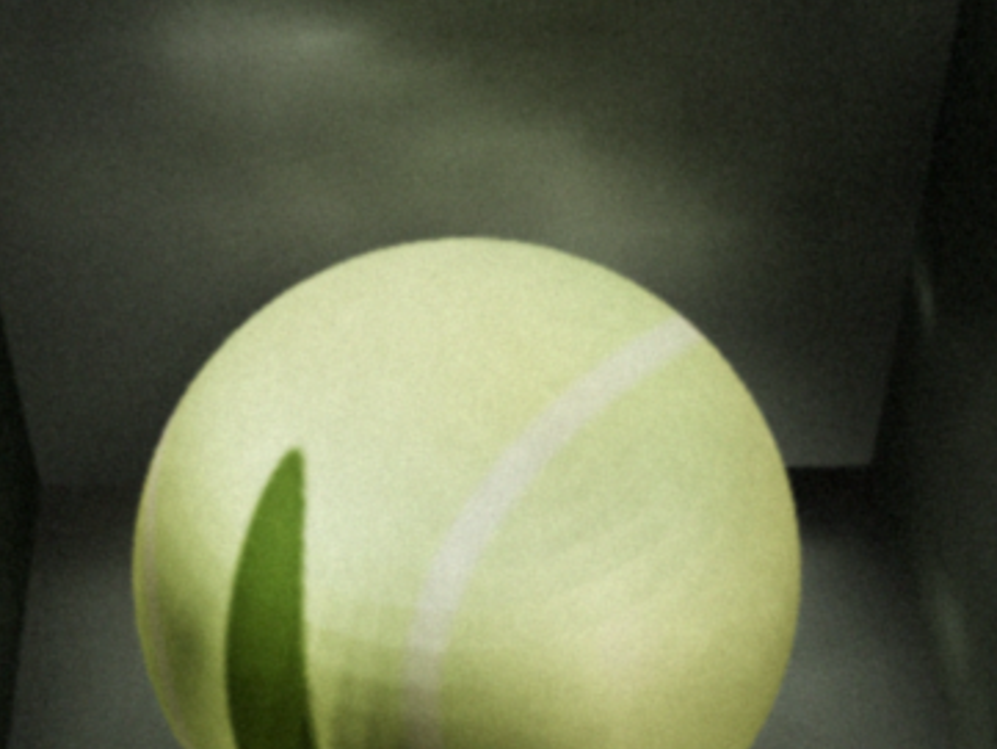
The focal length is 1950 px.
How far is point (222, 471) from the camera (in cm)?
16.3
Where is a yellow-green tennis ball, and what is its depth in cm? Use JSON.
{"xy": [515, 537], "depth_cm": 15.3}
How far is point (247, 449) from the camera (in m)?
0.162
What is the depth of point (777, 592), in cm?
16.7
